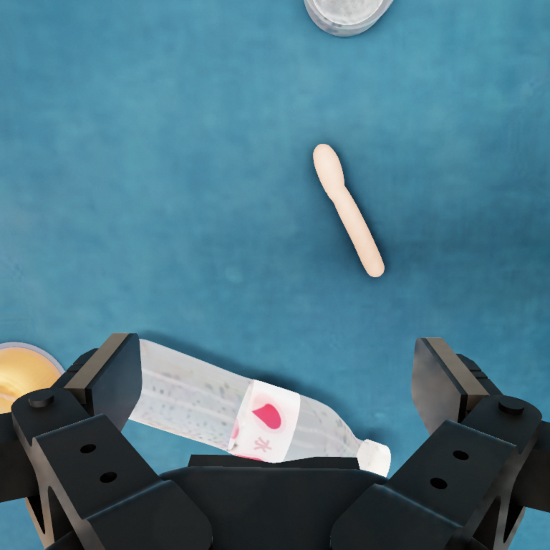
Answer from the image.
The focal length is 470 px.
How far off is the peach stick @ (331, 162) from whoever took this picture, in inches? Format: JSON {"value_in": 13.3}
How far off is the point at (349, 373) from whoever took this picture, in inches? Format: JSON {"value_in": 15.8}
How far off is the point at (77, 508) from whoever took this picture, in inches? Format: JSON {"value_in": 2.6}
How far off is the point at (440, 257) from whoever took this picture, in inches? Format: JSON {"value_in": 14.6}
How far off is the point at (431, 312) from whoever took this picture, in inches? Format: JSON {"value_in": 15.1}
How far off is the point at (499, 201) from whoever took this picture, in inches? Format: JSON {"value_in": 14.1}
